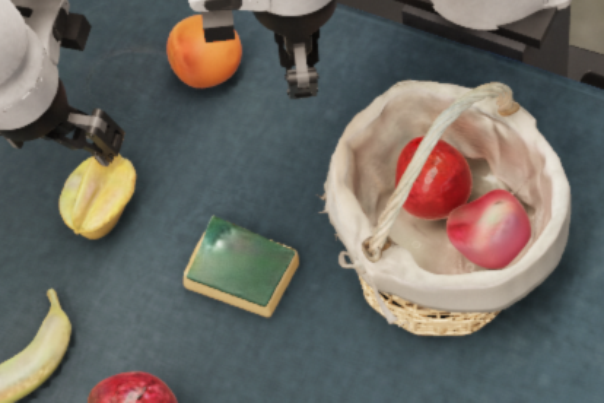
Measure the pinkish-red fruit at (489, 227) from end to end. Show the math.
True size: about 7.4 cm
Endpoints: (462, 255), (517, 200)
Size in pixels = sqrt((517 - 462)^2 + (255 - 200)^2) = 78 px
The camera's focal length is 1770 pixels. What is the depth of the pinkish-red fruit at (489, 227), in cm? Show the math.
Depth = focal length * true size / size in pixels = 1770 * 7.4 / 78 = 167.9 cm
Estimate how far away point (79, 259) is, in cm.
179.2
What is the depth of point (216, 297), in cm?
174.4
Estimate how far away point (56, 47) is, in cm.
156.3
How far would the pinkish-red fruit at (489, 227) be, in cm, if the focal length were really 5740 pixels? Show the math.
Depth = focal length * true size / size in pixels = 5740 * 7.4 / 78 = 544.6 cm
